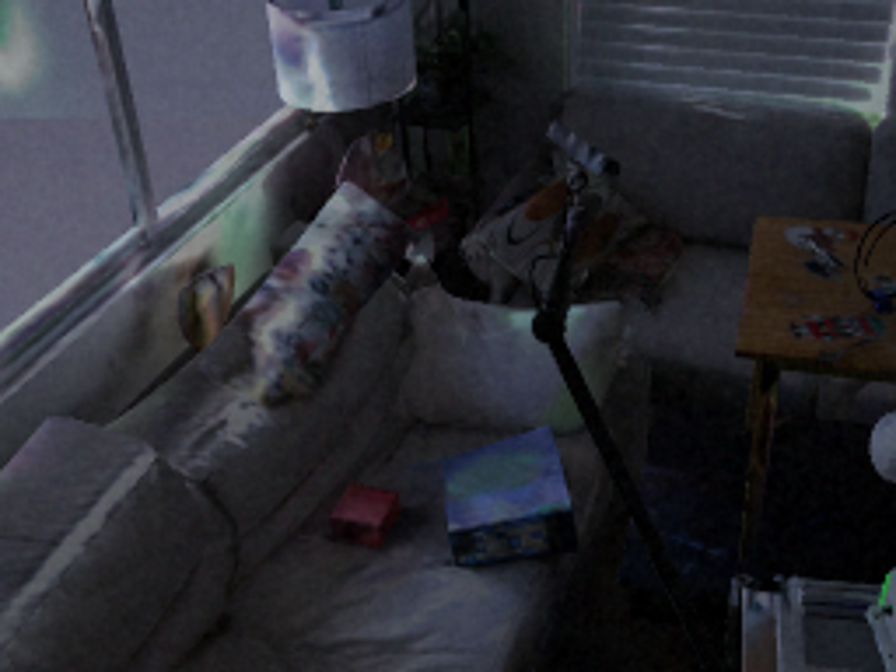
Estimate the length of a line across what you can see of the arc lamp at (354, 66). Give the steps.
Actual size ≈ 34.5 cm
Opposite edges: (276, 73), (416, 62)
Apparent size = √((416 - 276)² + (73 - 62)²) = 140 px
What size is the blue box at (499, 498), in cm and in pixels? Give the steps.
Actual size ≈ 26.1 cm
Opposite edges: (445, 507), (566, 487)
Apparent size = √((566 - 445)² + (507 - 487)²) = 123 px
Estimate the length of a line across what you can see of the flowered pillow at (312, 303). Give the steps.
Actual size ≈ 21.0 cm
Opposite edges: (273, 271), (342, 327)
Apparent size = √((342 - 273)² + (327 - 271)²) = 89 px
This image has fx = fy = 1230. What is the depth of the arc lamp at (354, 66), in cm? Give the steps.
Depth = focal length × actual size / apparent size = 1230 × 34.5 / 140 = 303.1 cm
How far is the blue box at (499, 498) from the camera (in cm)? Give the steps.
Depth = focal length × actual size / apparent size = 1230 × 26.1 / 123 = 261.0 cm
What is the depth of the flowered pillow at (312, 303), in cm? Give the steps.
Depth = focal length × actual size / apparent size = 1230 × 21.0 / 89 = 290.2 cm
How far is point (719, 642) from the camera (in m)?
2.68
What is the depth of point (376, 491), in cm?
271.8
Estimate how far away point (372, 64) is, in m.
2.97
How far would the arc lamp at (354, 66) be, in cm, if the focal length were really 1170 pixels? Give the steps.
Depth = focal length × actual size / apparent size = 1170 × 34.5 / 140 = 288.3 cm
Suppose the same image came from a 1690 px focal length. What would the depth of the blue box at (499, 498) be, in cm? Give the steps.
Depth = focal length × actual size / apparent size = 1690 × 26.1 / 123 = 358.6 cm
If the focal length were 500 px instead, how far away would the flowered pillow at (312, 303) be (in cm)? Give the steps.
Depth = focal length × actual size / apparent size = 500 × 21.0 / 89 = 118.0 cm
